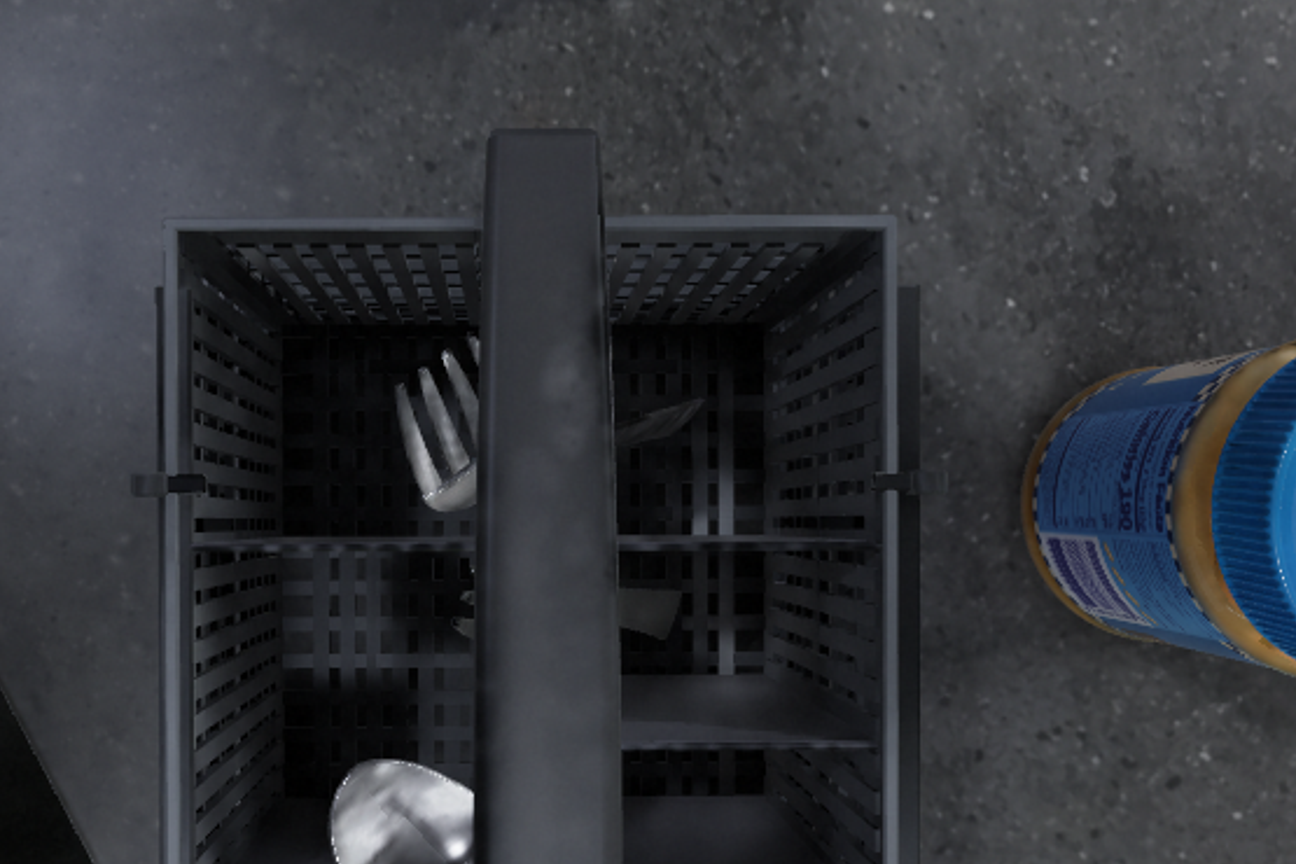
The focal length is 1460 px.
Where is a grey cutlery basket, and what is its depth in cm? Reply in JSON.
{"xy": [554, 676], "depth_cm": 19.4}
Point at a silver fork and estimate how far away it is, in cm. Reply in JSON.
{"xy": [463, 482], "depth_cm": 26.1}
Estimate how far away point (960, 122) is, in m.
0.41
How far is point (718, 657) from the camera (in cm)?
40.7
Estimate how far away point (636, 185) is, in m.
0.41
